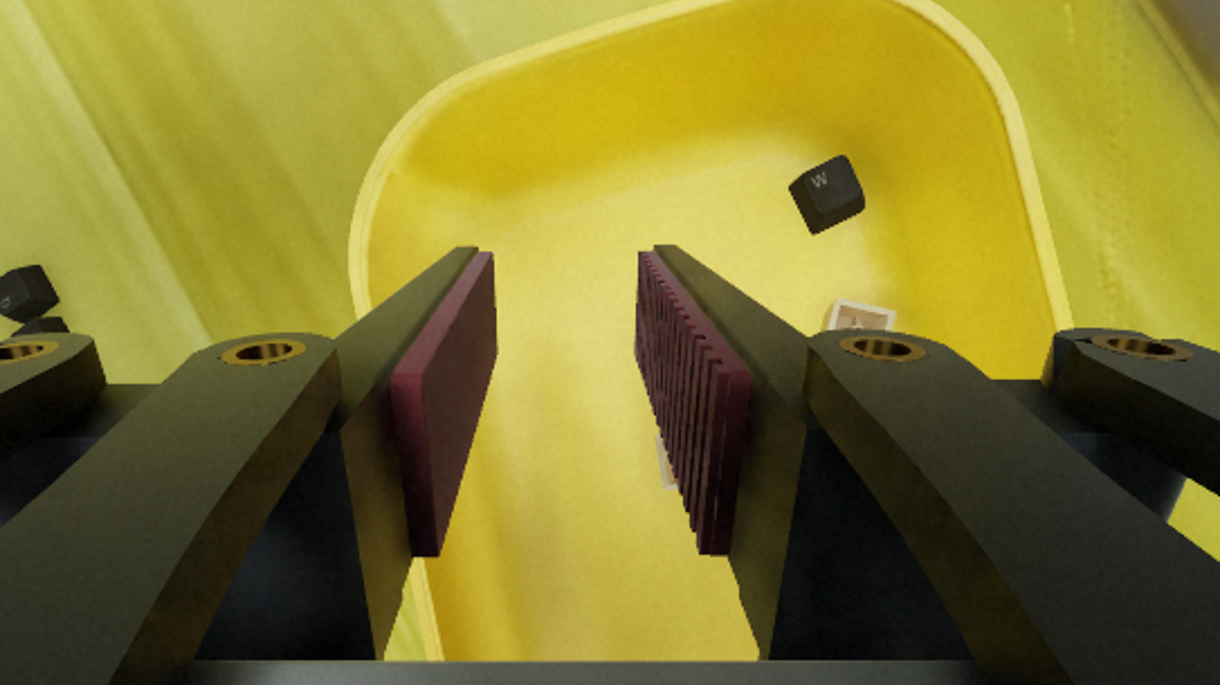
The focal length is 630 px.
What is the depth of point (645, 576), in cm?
20.6
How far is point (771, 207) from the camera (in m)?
0.20
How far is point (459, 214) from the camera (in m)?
0.20
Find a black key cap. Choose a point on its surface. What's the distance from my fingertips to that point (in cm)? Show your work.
Where the fingertips would meet: pixel (565, 305), depth: about 12.5 cm
Black key cap: pixel (830, 205), depth: about 18.9 cm
Ahead = object depth - fingertip depth = 18.9 - 12.5 = 6.4 cm
Right of the fingertips: about 8.0 cm
Down from the fingertips: about -4.0 cm
Distance = sqrt(ahead^2 + right^2 + down^2) = sqrt(6.4^2 + 8.0^2 + (-4.0)^2) = 11.0 cm
